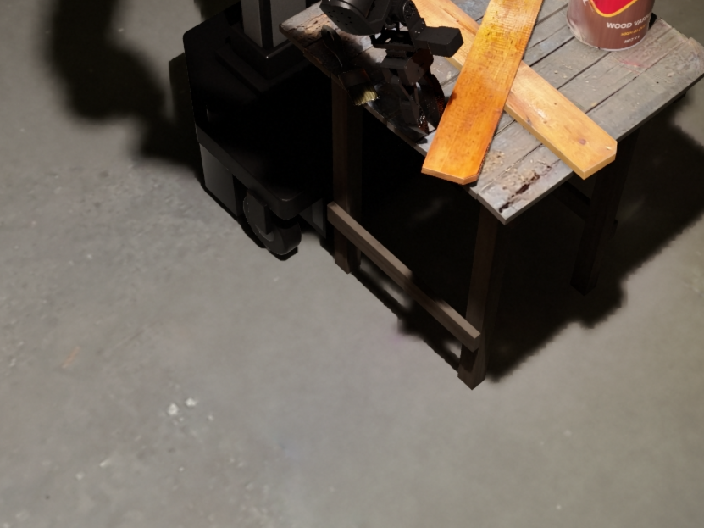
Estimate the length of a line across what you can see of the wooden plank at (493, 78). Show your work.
Real size: about 10.2 cm
Opposite edges: (462, 67), (512, 86)
Size in the image = sqrt((512 - 462)^2 + (86 - 67)^2) = 53 px
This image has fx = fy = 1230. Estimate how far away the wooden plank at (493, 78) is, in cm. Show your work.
Distance from the camera = focal length * real size / size in the image = 1230 * 10.2 / 53 = 236.7 cm
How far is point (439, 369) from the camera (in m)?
2.913
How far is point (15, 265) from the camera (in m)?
3.028
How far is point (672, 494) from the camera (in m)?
2.748
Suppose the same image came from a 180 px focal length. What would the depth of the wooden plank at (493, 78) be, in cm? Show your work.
Distance from the camera = focal length * real size / size in the image = 180 * 10.2 / 53 = 34.6 cm
